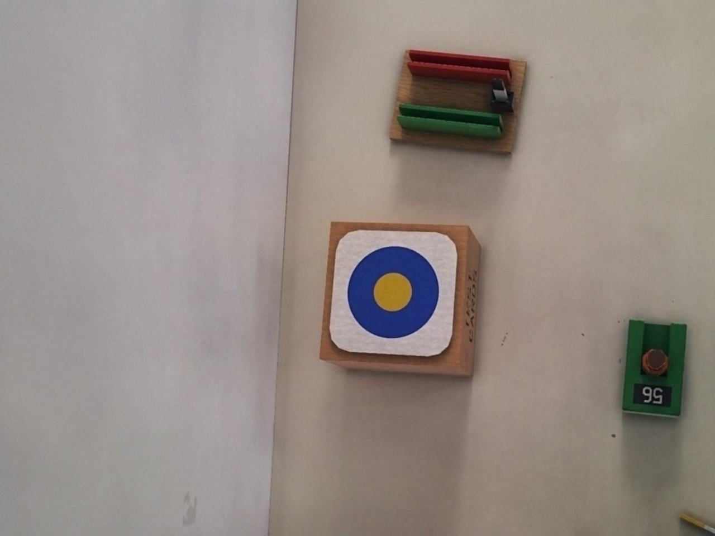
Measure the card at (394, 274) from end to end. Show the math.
Physical span ≈ 12.2 cm
Opposite edges: (389, 353), (397, 231)
Span in pixels = √((397 - 389)² + (353 - 231)²) = 122 px
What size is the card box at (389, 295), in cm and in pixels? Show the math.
Physical span ≈ 15.9 cm
Opposite edges: (325, 291), (477, 301)
Span in pixels = √((477 - 325)² + (301 - 291)²) = 152 px
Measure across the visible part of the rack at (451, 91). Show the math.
Physical span ≈ 13.7 cm
Opposite edges: (397, 93), (519, 107)
Span in pixels = √((519 - 397)² + (107 - 93)²) = 123 px
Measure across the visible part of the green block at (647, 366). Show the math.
Physical span ≈ 5.6 cm
Opposite edges: (625, 365), (683, 370)
Span in pixels = √((683 - 625)² + (370 - 365)²) = 58 px
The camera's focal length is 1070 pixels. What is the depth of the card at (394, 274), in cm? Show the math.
Depth = focal length · physical span / span in pixels = 1070 · 12.2 / 122 = 107.0 cm
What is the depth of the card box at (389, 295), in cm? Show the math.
Depth = focal length · physical span / span in pixels = 1070 · 15.9 / 152 = 111.9 cm
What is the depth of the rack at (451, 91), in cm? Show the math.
Depth = focal length · physical span / span in pixels = 1070 · 13.7 / 123 = 119.2 cm
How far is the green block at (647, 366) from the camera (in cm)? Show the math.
Depth = focal length · physical span / span in pixels = 1070 · 5.6 / 58 = 103.3 cm
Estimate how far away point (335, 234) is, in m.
1.082
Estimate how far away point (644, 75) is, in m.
1.144
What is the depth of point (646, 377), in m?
1.057
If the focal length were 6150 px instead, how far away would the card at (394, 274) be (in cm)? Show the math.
Depth = focal length · physical span / span in pixels = 6150 · 12.2 / 122 = 615.0 cm
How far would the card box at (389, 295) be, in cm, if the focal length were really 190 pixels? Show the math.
Depth = focal length · physical span / span in pixels = 190 · 15.9 / 152 = 19.9 cm
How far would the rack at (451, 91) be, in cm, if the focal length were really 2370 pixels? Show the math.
Depth = focal length · physical span / span in pixels = 2370 · 13.7 / 123 = 264.0 cm
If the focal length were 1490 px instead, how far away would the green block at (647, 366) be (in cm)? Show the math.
Depth = focal length · physical span / span in pixels = 1490 · 5.6 / 58 = 143.9 cm
